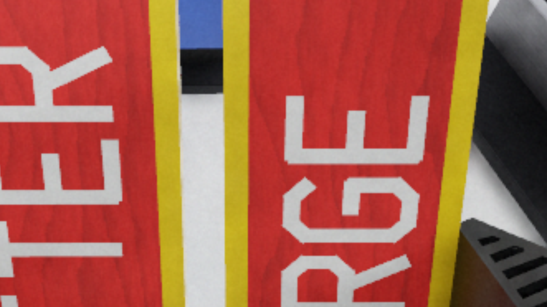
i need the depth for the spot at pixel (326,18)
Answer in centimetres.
Its depth is about 11.8 cm.
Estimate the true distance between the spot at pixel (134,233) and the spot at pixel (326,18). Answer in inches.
Estimated: 2.0 in.
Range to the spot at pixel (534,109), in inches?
Roughly 15.6 in from the viewpoint.
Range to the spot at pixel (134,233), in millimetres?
Somewhere near 135 mm.
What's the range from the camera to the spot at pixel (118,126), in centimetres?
I'd estimate 12.5 cm.
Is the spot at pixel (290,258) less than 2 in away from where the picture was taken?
no
